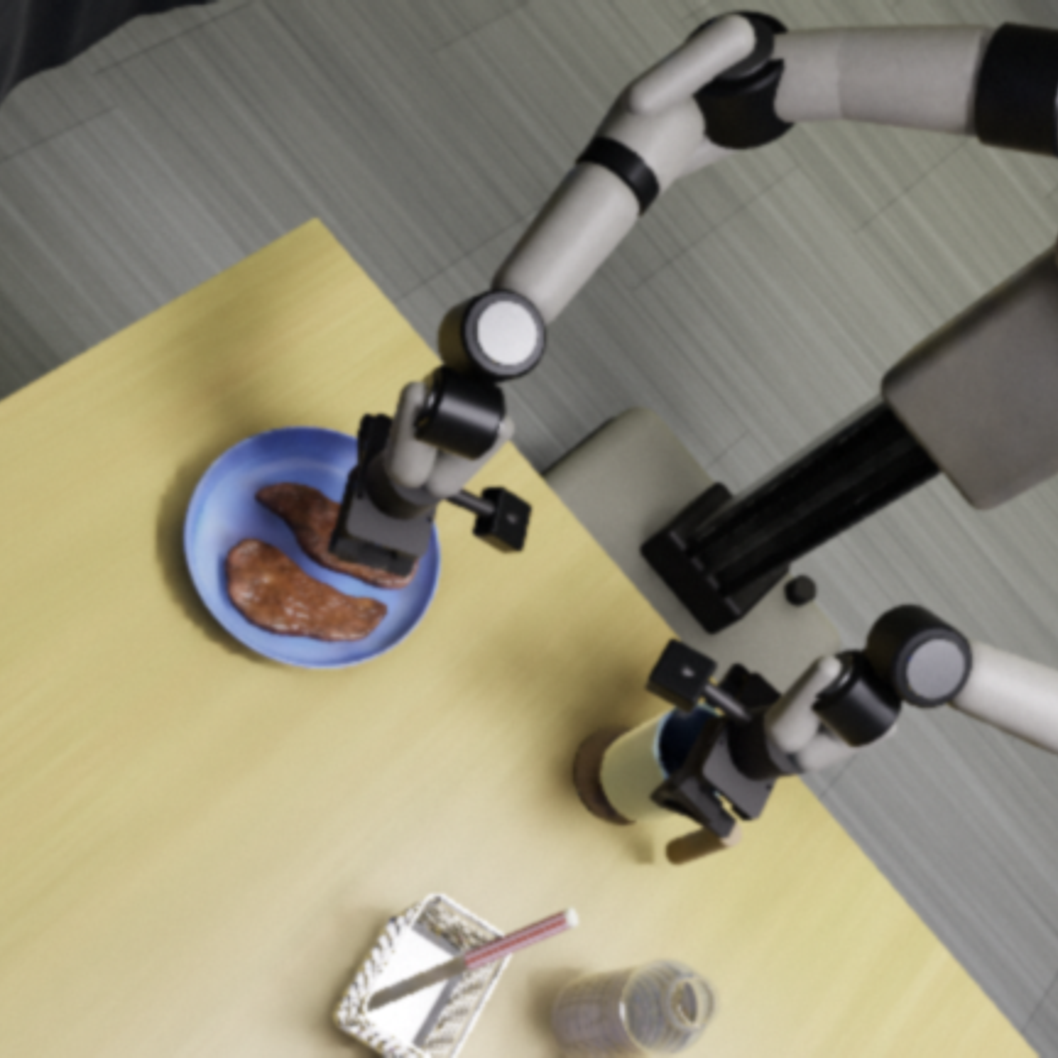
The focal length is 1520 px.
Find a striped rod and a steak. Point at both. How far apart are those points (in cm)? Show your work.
Striped rod: at (500, 944), depth ≈ 113.2 cm
Steak: at (292, 606), depth ≈ 123.2 cm
Offset across the image ≈ 30.8 cm
Depth offset = 123.2 - 113.2 = 10.0 cm
Straight-line distance = sqrt(offset across the image^2 + depth offset^2) = sqrt(30.8^2 + 10.0^2) = 32.4 cm
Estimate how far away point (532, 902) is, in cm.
127.3
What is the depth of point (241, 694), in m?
1.209
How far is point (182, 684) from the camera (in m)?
1.189
